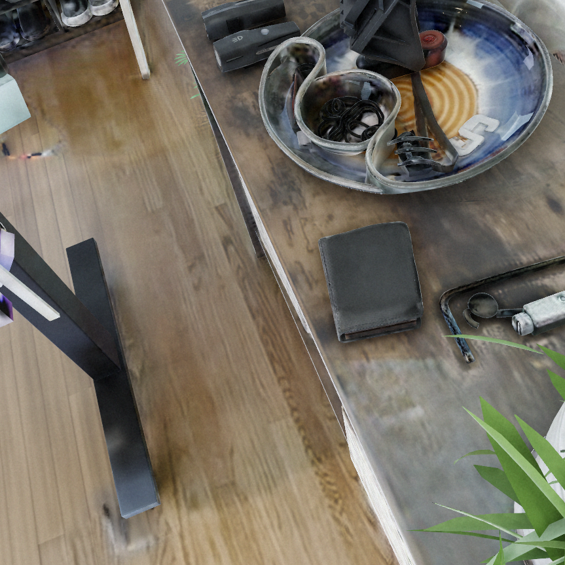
**Please tell me whether the point at [107, 27] or the point at [236, 242] is farther from the camera.**
point at [107, 27]

**Estimate the camera's range to the black torch at [222, 23]. (in centimetres) Digits only.**
75

**How far is the wallet at [369, 293] from where the picture was taken? (in centimetres) Digits only.**
53

**Is the point at [393, 195] nearer the camera than the point at [171, 296], or is it the reverse?**
point at [393, 195]

**How far back from the lens is the point at [14, 418]? (in centimetres) Digits only.**
139

**Give the depth of the point at [123, 201] relative to the camera. (in centimetres) Digits only.**
168

